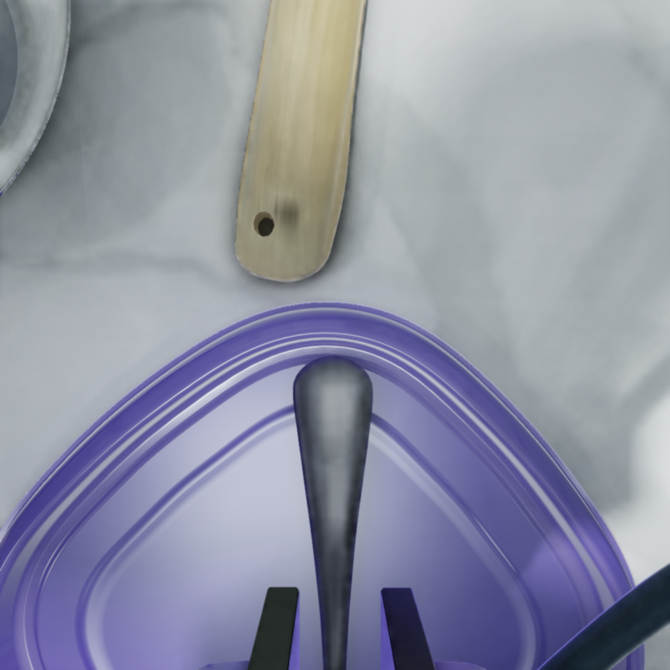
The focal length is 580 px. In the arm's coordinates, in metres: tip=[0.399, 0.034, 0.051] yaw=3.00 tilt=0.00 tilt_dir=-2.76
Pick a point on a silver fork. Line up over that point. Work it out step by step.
Silver fork: at (322, 401)
Going straight down, the gripper lands at: (340, 579)
Offset right in the image: about -0.005 m
Offset up in the image: about 0.050 m
Image right, in the arm's axes = (cos(yaw), sin(yaw)) = (cos(3.00), sin(3.00)) = (-0.990, 0.141)
Image up, in the arm's axes = (-sin(yaw), cos(yaw)) = (-0.141, -0.990)
Move = offset right * image right + offset up * image up = -0.005 * (-0.990, 0.141) + 0.050 * (-0.141, -0.990) = (-0.002, -0.050) m
New position = tip + move = (0.399, 0.034) + (-0.002, -0.050) = (0.397, -0.016) m
Distance to move = sqrt((-0.002)^2 + (-0.050)^2) = 0.050 m
Lined up to begin with (within 0.02 m)? 0.050 >= 0.02, so no
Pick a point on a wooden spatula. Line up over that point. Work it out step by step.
Wooden spatula: at (288, 136)
Going straight down, the gripper lands at: (340, 579)
Offset right in the image: about -0.014 m
Offset up in the image: about 0.122 m
Image right, in the arm's axes = (cos(yaw), sin(yaw)) = (cos(3.00), sin(3.00)) = (-0.990, 0.141)
Image up, in the arm's axes = (-sin(yaw), cos(yaw)) = (-0.141, -0.990)
Move = offset right * image right + offset up * image up = -0.014 * (-0.990, 0.141) + 0.122 * (-0.141, -0.990) = (-0.003, -0.123) m
New position = tip + move = (0.399, 0.034) + (-0.003, -0.123) = (0.396, -0.089) m
Distance to move = sqrt((-0.003)^2 + (-0.123)^2) = 0.123 m
Lined up to begin with (within 0.02 m)? 0.123 >= 0.02, so no
